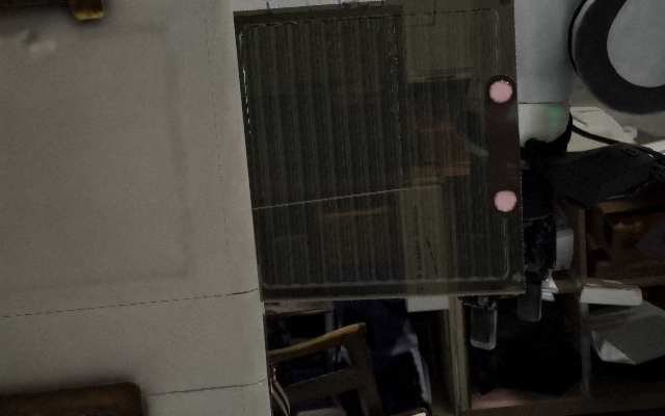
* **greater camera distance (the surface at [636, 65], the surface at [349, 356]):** surface at [349, 356]
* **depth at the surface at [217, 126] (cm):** 67.5
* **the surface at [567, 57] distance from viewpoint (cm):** 86.1
